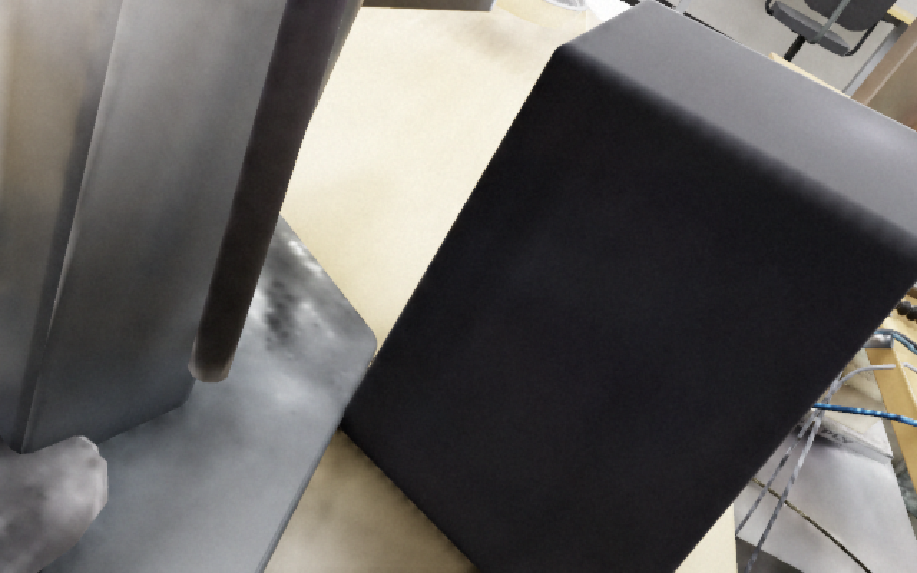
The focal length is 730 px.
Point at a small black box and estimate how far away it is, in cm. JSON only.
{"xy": [665, 146], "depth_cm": 18.6}
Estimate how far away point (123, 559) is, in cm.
19.4
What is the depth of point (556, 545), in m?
0.228
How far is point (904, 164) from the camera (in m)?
0.192
